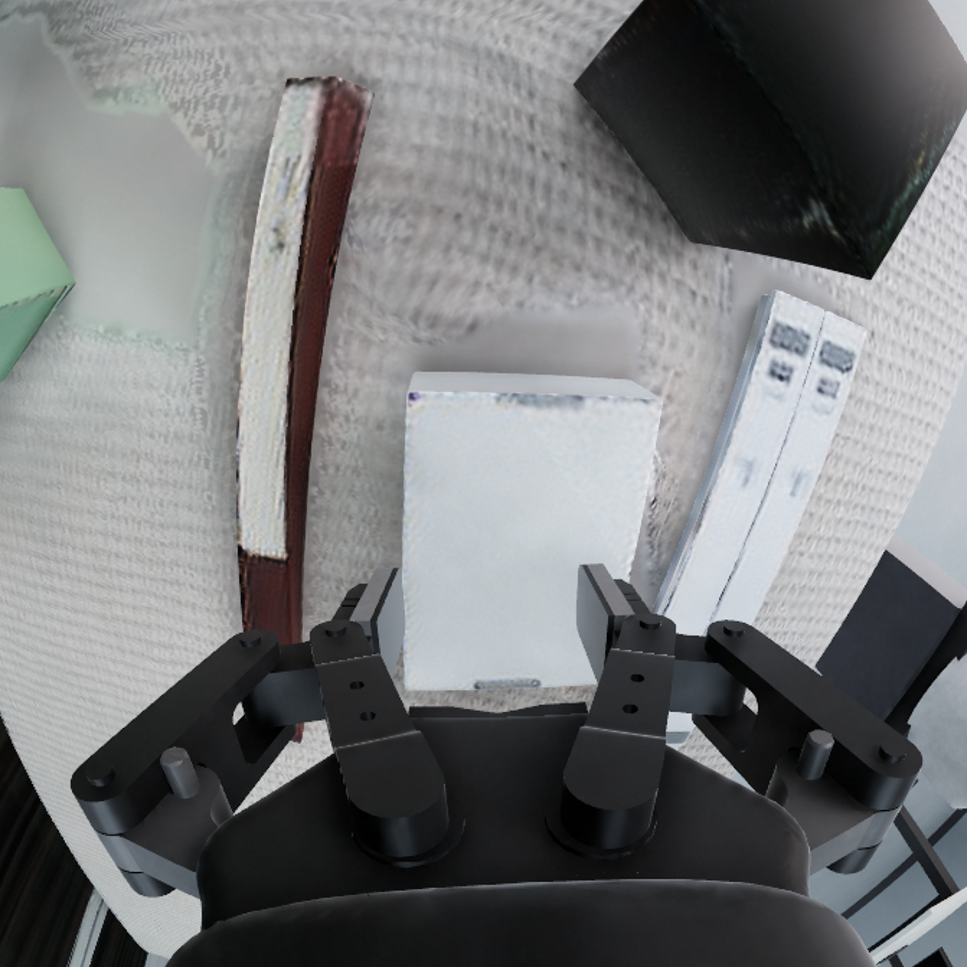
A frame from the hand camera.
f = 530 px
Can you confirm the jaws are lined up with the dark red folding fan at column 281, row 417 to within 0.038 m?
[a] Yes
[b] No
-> b
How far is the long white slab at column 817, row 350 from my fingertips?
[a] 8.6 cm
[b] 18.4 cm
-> b
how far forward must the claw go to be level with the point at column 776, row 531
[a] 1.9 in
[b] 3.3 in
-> b
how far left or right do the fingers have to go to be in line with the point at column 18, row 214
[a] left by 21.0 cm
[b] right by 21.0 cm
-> a
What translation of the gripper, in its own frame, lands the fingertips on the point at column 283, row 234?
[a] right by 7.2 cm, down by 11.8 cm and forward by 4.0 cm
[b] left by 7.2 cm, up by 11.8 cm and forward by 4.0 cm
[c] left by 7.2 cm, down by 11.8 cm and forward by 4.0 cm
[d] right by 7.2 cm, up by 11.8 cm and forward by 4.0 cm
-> b
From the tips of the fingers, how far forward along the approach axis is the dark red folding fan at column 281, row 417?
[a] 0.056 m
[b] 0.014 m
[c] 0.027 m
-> a
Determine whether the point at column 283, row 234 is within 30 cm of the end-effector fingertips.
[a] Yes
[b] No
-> a
